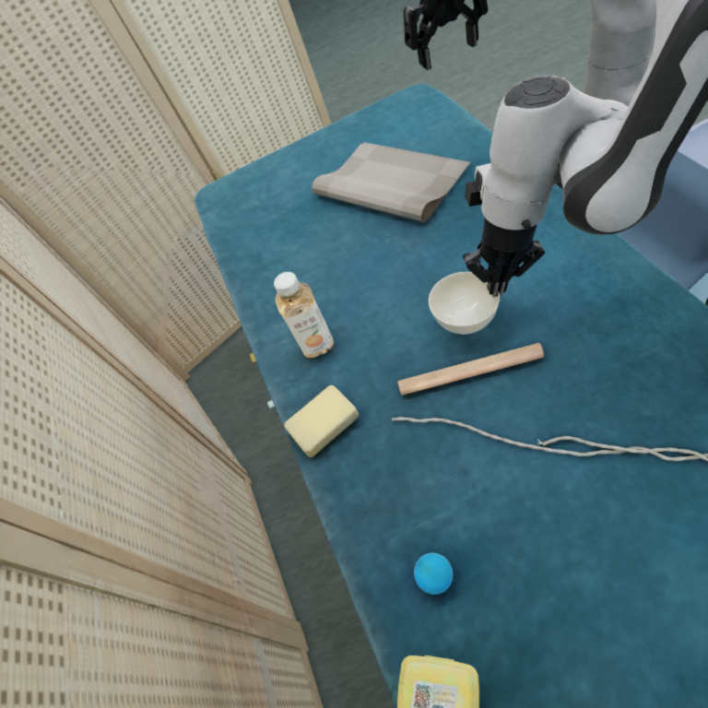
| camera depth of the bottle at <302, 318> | 89.9 cm |
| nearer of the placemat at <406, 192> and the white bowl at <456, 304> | The white bowl |
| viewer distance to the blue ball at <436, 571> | 68.1 cm |
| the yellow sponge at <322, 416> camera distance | 87.3 cm |
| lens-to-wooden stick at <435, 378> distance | 87.1 cm |
